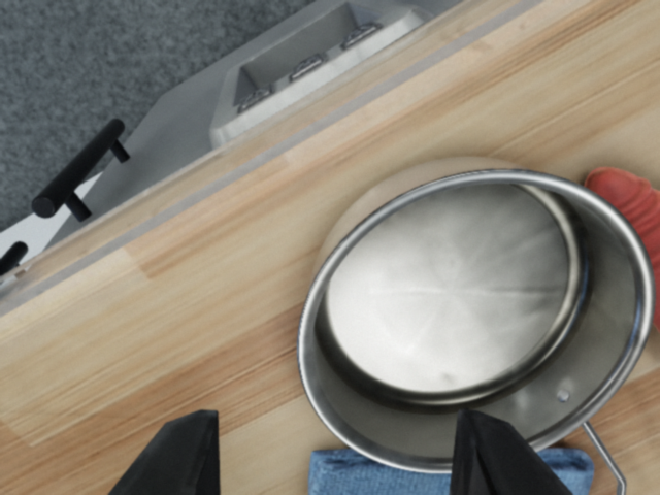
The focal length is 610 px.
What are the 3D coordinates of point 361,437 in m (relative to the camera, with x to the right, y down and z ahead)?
(0.009, 0.056, 0.179)

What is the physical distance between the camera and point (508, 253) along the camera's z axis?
0.623 ft

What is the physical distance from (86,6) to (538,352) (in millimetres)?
671

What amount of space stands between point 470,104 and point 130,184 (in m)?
0.233

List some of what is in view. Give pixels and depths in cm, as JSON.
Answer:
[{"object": "silver pot", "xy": [526, 349], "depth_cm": 20.6}]

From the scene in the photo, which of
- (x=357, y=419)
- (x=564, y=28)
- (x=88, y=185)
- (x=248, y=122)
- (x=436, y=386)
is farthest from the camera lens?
(x=88, y=185)

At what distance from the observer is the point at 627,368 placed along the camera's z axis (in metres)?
0.179

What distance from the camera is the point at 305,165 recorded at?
0.173m

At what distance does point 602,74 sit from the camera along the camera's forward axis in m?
0.172

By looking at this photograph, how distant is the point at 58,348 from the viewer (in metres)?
0.189

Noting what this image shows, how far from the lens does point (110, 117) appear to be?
74.5 centimetres

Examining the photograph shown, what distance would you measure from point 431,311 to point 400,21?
144mm

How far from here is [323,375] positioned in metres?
0.181

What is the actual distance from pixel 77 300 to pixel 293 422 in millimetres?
82

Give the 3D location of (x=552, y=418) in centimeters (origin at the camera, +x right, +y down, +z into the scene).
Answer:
(6.9, 5.3, 19.1)

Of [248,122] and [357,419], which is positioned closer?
[357,419]

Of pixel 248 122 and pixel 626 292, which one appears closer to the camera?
pixel 626 292

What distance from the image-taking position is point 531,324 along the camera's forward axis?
0.663 feet
